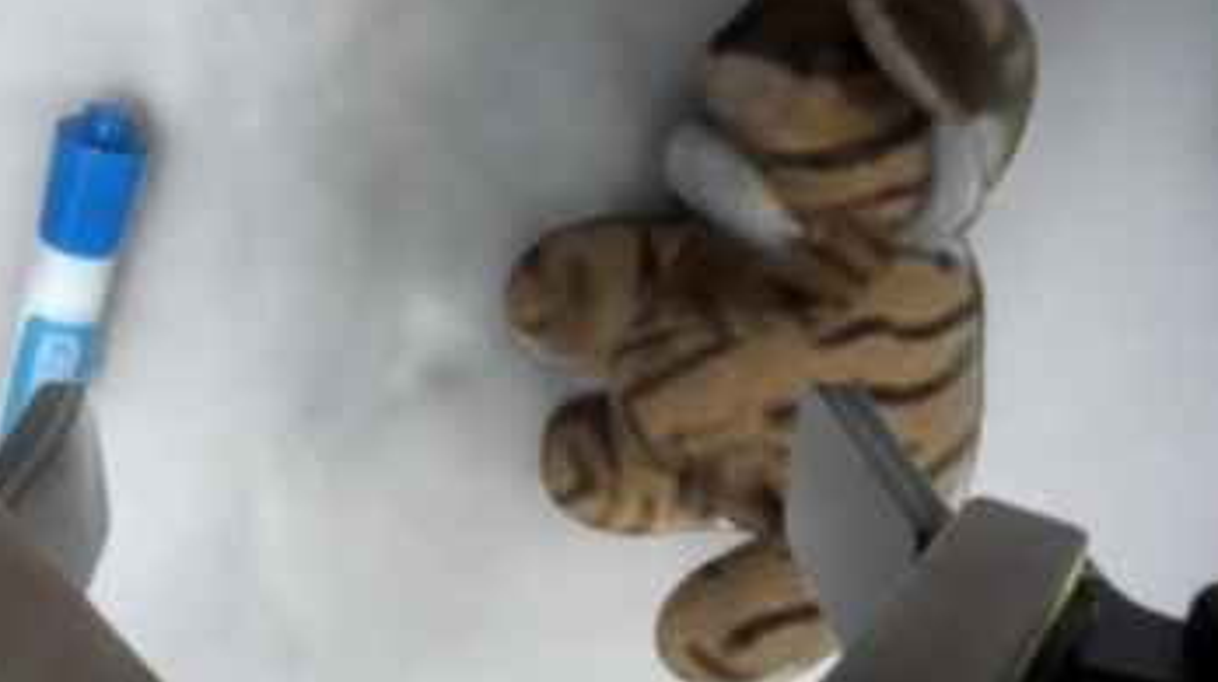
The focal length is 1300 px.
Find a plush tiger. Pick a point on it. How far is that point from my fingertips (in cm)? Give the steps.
Where the fingertips would meet: pixel (447, 403), depth ~ 17.1 cm
Plush tiger: pixel (929, 106), depth ~ 20.1 cm
Ahead = object depth - fingertip depth = 20.1 - 17.1 = 3.0 cm
Right of the fingertips ~ 7.5 cm
Down from the fingertips ~ -4.4 cm
Distance = sqrt(ahead**2 + right**2 + down**2) = sqrt(3.0**2 + 7.5**2 + (-4.4)**2) = 9.2 cm
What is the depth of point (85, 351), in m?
0.272
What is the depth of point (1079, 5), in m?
0.258
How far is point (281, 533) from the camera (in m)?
0.307
